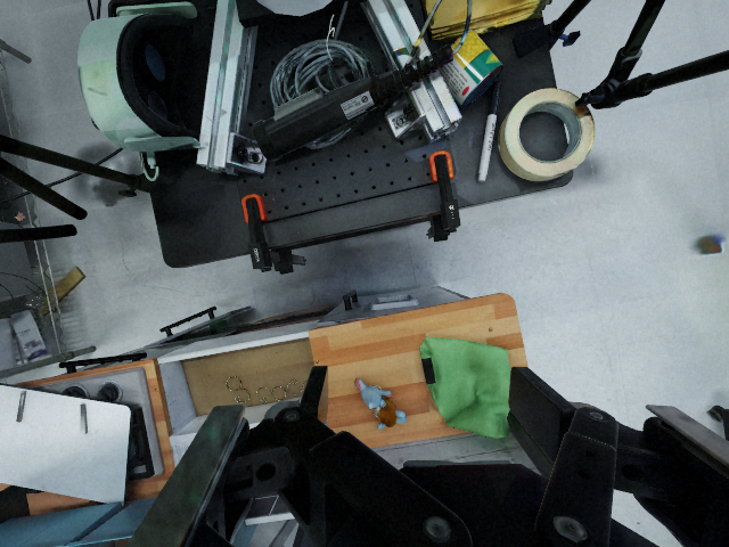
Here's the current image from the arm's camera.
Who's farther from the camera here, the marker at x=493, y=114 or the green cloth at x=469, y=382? The green cloth
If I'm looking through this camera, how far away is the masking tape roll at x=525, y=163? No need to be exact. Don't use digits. Sixteen inches
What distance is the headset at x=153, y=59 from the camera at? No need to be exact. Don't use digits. Seventeen inches
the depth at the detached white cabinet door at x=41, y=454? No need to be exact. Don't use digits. Twenty-five inches
